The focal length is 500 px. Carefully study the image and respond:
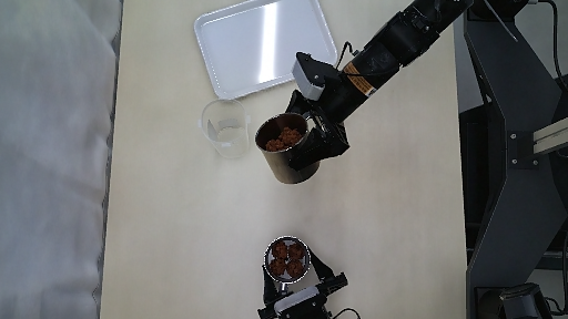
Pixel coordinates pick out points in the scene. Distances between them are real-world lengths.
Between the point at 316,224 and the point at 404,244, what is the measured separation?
17.4 centimetres

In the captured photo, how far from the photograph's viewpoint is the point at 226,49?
1030mm

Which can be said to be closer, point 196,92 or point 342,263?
point 342,263

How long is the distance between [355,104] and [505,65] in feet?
1.518

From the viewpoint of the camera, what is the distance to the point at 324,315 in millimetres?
798

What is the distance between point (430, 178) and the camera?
98.7 centimetres

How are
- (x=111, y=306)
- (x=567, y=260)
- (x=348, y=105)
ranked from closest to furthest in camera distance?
(x=348, y=105), (x=111, y=306), (x=567, y=260)

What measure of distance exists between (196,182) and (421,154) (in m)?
0.452

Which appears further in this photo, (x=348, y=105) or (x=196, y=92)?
(x=196, y=92)

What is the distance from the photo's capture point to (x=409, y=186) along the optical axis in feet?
3.228

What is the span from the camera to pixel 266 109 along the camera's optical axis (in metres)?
1.011

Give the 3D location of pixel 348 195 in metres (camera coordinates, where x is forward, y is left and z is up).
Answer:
(0.979, -0.128, -0.071)

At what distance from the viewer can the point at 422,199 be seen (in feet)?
3.213

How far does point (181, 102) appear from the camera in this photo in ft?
3.320

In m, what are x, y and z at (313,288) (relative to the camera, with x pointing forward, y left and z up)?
(0.785, -0.047, -0.205)

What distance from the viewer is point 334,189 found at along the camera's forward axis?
981mm

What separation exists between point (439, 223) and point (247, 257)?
1.250 feet
